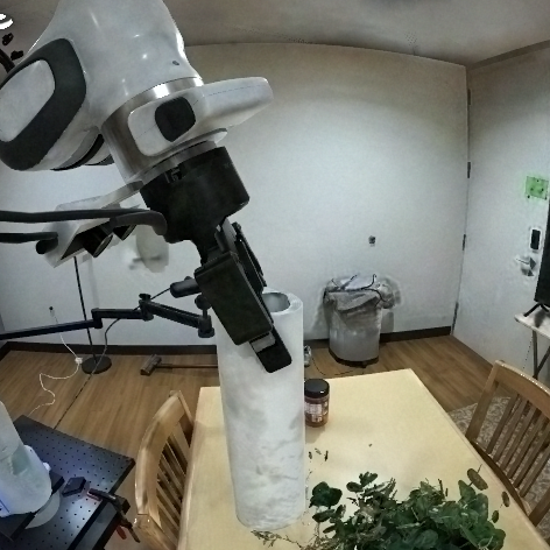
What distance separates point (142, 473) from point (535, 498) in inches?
67.84

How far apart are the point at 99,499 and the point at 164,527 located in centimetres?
92.1

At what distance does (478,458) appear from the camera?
2.286ft

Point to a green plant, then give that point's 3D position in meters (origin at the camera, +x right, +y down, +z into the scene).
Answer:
[436,535], at (0.240, 0.407, 0.385)

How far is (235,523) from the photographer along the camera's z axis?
600 mm

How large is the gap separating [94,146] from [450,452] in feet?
3.185

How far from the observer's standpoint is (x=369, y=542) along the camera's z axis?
43.7cm

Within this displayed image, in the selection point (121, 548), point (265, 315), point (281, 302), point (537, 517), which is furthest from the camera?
point (121, 548)

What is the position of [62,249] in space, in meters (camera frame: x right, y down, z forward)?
(-0.132, -0.015, 0.186)

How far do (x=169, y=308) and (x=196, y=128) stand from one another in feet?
2.500

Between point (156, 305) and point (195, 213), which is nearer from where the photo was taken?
point (195, 213)

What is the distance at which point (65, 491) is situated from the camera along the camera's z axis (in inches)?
22.40

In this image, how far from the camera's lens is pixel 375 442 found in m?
0.825

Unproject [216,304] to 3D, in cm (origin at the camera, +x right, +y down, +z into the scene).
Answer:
(-3.6, 1.8, 21.0)

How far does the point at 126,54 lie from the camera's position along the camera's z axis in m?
0.184

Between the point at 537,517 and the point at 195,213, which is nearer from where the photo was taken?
the point at 195,213

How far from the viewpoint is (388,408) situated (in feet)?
3.147

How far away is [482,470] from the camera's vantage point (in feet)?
2.148
